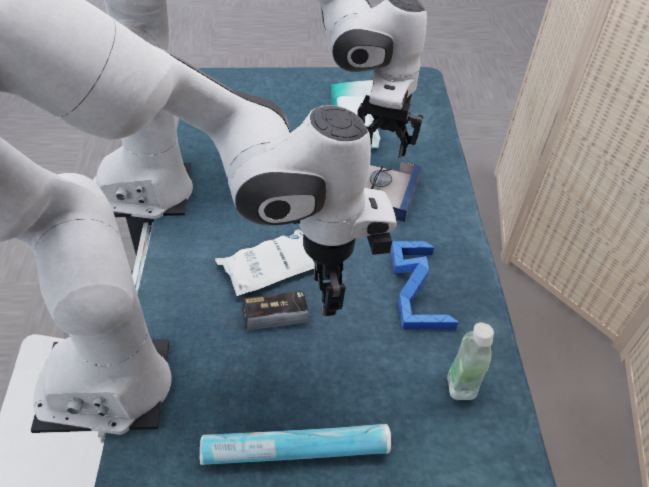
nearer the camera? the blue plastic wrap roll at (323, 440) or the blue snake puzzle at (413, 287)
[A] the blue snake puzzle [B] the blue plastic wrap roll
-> [B]
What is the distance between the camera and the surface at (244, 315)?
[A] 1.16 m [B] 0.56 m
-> [A]
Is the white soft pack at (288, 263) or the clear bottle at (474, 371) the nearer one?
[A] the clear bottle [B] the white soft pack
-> [A]
